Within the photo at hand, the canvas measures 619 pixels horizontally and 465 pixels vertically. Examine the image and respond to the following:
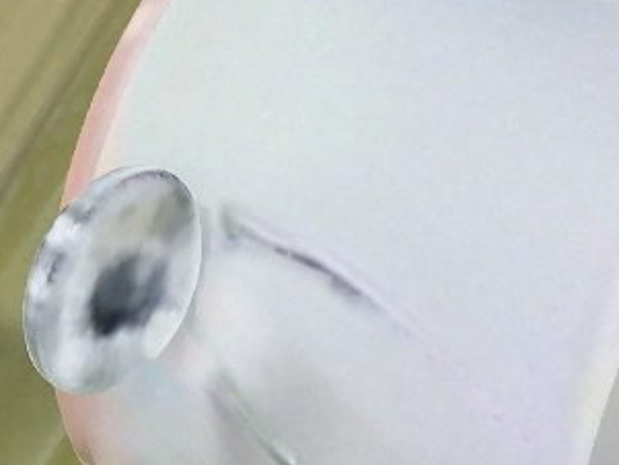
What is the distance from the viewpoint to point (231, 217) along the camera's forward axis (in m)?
0.59

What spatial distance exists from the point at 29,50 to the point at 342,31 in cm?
39.2

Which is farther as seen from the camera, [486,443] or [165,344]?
[165,344]

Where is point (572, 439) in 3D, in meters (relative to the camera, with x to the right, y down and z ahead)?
(0.060, 0.047, 0.530)

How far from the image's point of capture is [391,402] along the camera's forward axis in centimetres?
56.0

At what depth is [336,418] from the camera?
57.2 centimetres

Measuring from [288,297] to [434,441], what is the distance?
53 millimetres

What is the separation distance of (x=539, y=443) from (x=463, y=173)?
0.07 meters

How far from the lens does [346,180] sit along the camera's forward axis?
0.57 m

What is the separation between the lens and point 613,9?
0.56m

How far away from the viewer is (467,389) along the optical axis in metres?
0.55

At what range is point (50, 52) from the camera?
37.51 inches

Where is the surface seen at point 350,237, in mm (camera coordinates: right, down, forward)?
(10, 1, 567)

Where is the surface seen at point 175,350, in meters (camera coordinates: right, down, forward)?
(-0.035, 0.031, 0.602)

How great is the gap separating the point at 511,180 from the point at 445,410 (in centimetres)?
5.7

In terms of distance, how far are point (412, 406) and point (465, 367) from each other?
0.061 feet

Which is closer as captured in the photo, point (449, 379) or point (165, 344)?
point (449, 379)

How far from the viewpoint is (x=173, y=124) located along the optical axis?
60.0cm

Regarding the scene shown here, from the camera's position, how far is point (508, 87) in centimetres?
56.0

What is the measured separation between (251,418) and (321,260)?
0.160ft

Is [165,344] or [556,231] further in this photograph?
[165,344]
